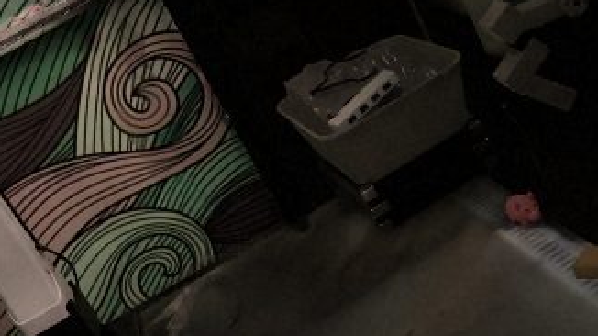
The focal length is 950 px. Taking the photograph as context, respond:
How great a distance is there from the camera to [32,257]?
0.902m

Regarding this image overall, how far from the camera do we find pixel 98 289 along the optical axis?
128.2 cm

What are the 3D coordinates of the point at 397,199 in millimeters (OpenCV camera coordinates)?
(115, 37, 1126)

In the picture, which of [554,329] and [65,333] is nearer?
[554,329]

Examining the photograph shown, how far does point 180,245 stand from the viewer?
1.292 metres

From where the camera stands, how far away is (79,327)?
36.23 inches

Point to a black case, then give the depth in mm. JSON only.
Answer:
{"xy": [420, 179], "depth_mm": 1125}

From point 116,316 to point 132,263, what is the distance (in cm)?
7.9

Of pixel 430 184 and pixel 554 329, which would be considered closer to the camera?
pixel 554 329

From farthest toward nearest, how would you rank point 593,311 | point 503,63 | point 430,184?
point 430,184 → point 503,63 → point 593,311

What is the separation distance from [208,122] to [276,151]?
9.8 centimetres

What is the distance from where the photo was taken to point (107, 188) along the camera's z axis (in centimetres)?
125.1

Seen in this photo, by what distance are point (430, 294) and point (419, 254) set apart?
9.0 centimetres

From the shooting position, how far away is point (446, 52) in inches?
44.95

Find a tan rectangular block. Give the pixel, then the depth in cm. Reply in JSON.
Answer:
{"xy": [589, 257], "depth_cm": 87.0}

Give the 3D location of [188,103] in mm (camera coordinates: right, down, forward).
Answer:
(-145, -84, 1246)

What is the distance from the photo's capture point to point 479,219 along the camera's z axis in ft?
3.472

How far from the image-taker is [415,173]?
1122 millimetres

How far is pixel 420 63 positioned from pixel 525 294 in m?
0.428
